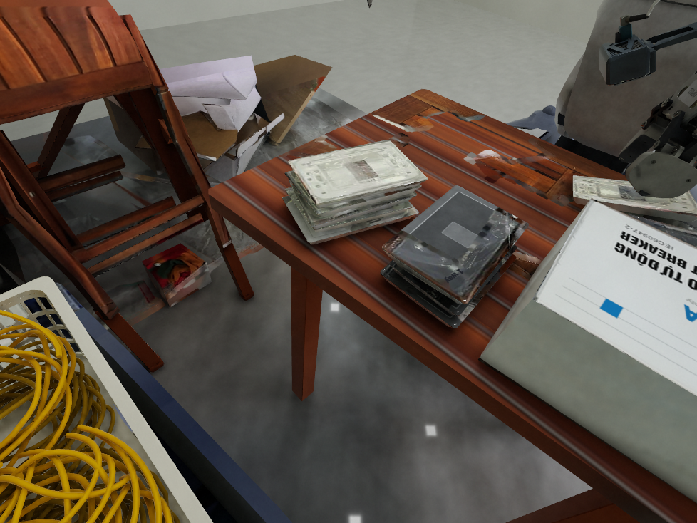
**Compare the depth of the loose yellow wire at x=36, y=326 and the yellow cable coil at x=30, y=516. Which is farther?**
the loose yellow wire

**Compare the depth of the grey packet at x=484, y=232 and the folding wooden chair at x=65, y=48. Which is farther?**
the folding wooden chair

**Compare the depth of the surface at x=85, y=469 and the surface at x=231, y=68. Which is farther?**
the surface at x=231, y=68

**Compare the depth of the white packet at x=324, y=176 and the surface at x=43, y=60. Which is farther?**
the surface at x=43, y=60

